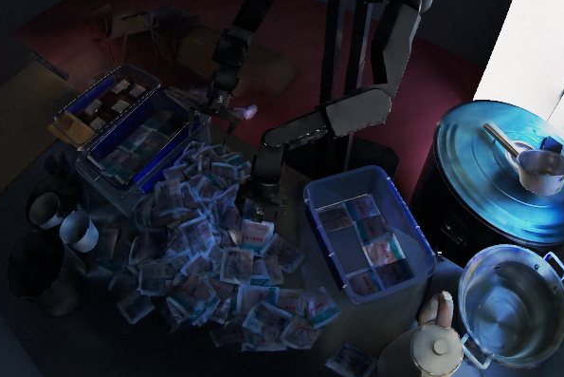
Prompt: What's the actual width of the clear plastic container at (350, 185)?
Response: Approximately 25.7 cm.

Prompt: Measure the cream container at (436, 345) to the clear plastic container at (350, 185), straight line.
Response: Approximately 55.5 cm.

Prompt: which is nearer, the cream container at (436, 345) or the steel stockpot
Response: The cream container.

